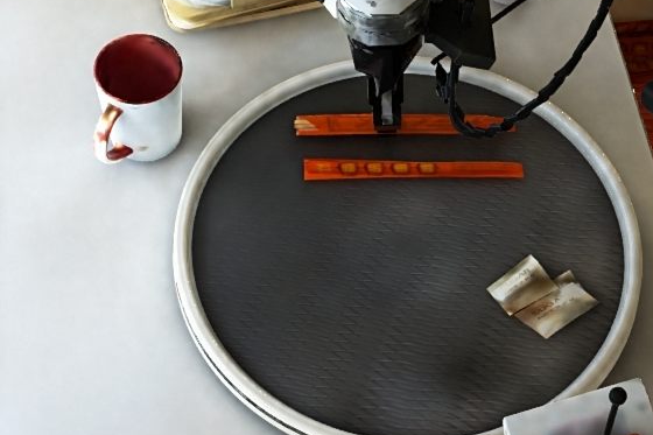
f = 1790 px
Prompt: Please check if the white mug at x=127, y=98's width goes beyond 0.2 metres. Reply YES or NO.
Response: NO

Prompt: How far back from the lens is the pack at x=440, y=123? A rough figure will do.
Response: approximately 1.8 metres

Prompt: Depth reading at the white mug at x=127, y=98? A rough figure will do.
Response: approximately 1.8 metres

